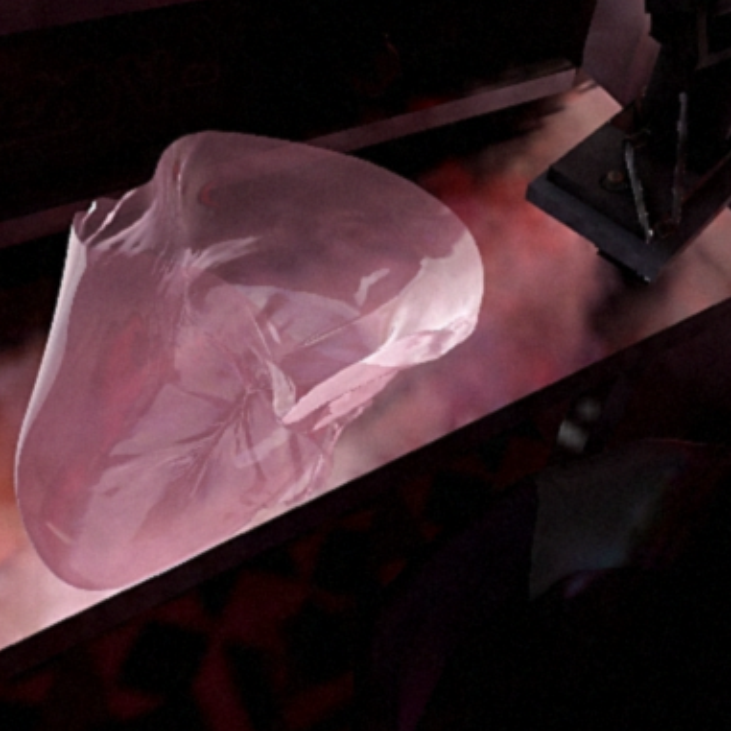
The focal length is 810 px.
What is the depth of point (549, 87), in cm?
68.5
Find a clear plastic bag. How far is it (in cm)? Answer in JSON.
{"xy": [169, 329], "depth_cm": 40.2}
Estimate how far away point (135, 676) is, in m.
1.132
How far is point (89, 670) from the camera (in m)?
1.129
